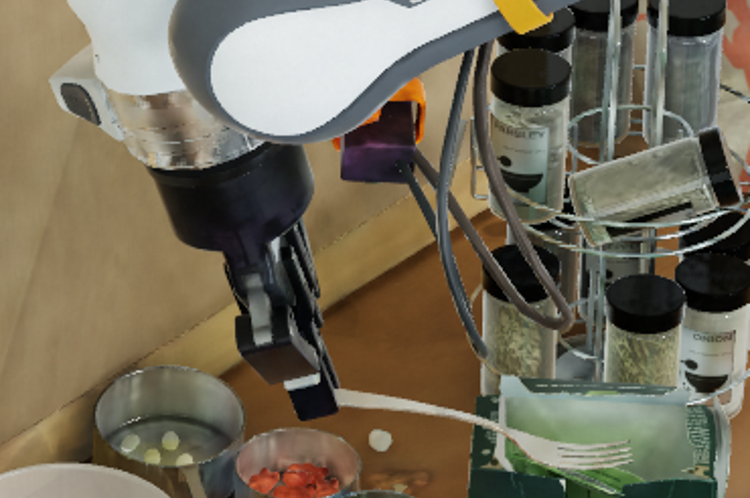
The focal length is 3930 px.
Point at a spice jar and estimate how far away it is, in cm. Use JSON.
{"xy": [631, 328], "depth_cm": 220.1}
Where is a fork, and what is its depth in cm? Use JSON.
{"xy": [540, 452], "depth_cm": 202.5}
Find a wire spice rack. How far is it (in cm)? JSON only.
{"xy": [588, 353], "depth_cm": 233.8}
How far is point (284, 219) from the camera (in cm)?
191.2
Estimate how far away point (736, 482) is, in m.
2.25
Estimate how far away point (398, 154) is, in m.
1.85
